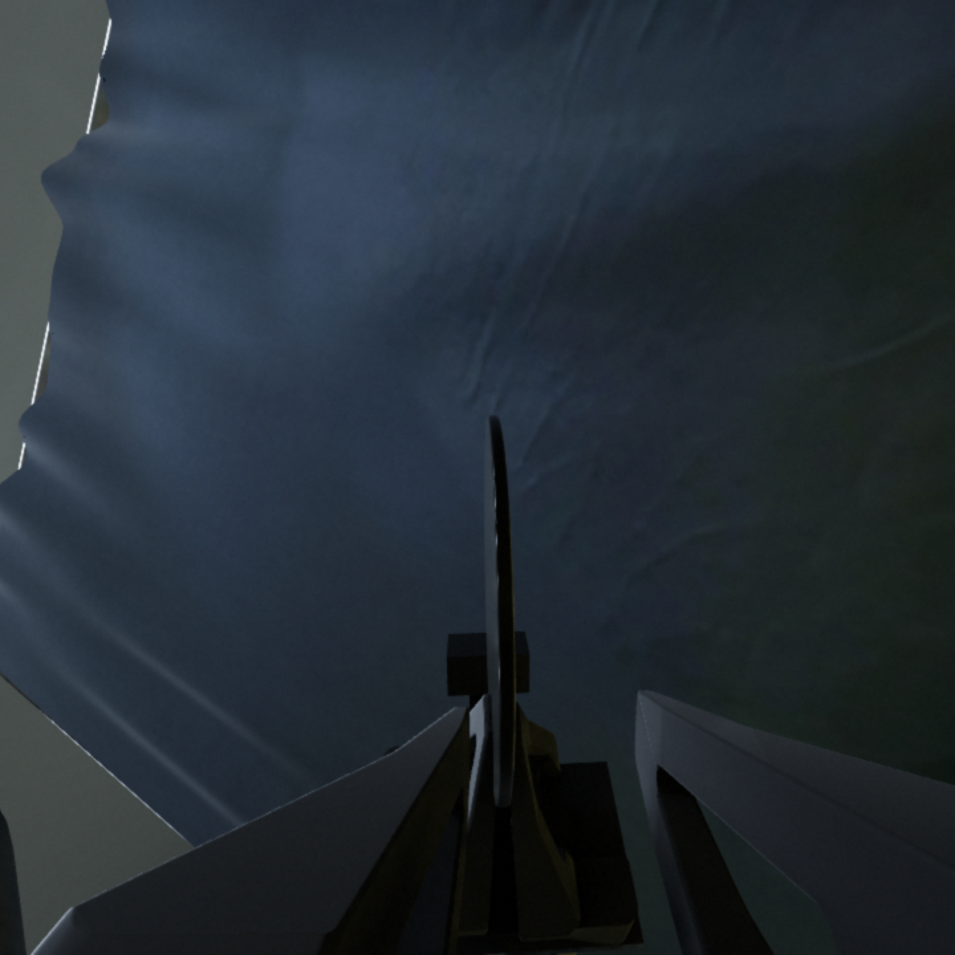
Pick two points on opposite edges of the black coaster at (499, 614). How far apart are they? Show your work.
Actual size ~ 9.7 cm
Opposite edges: (495, 415), (504, 807)
Size in pixels = sqrt((504 - 495)**2 + (807 - 415)**2) = 392 px
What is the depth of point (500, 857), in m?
0.22
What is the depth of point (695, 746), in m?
0.08
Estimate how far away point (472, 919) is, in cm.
18.0
